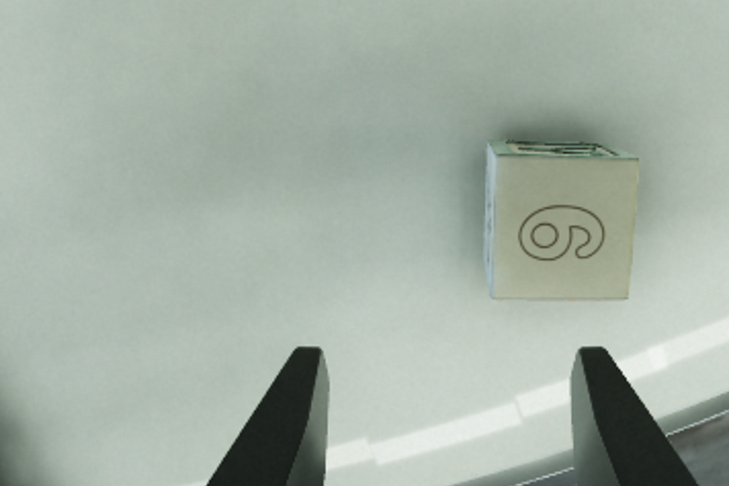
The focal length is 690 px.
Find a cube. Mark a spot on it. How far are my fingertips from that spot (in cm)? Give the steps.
Where the fingertips would meet: at (450, 366), depth ≈ 10.4 cm
Cube: at (570, 214), depth ≈ 13.7 cm
Forward = object depth - fingertip depth = 13.7 - 10.4 = 3.3 cm
Right of the fingertips ≈ 2.5 cm
Down from the fingertips ≈ -2.2 cm
Total distance = √(forward² + right² + down²) = √(3.3² + 2.5² + (-2.2)²) = 4.7 cm
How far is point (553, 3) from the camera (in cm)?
16.0
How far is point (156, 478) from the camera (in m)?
0.183
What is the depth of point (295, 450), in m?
0.082
